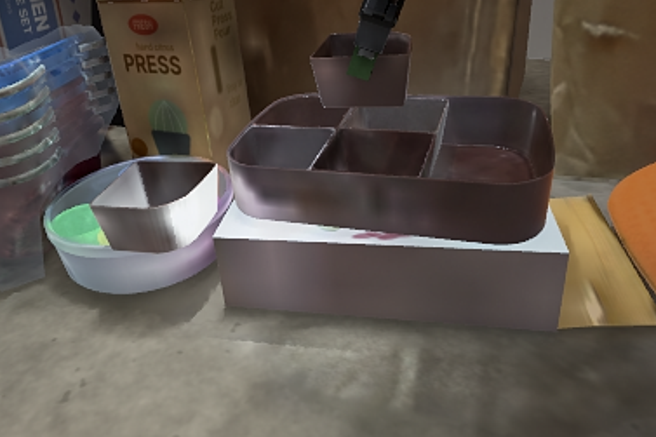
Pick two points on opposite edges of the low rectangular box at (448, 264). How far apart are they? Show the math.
Physical size ≈ 40.9 cm
Endpoints: (219, 269), (629, 261)
Apparent size = √((629 − 219)² + (269 − 261)²) = 410 px
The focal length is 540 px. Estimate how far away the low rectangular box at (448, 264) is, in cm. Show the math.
Depth = focal length × physical size / apparent size = 540 × 40.9 / 410 = 53.9 cm
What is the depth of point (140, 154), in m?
0.79
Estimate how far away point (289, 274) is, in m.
0.52
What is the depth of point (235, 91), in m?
0.77
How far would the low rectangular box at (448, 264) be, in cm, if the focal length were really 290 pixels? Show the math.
Depth = focal length × physical size / apparent size = 290 × 40.9 / 410 = 28.9 cm
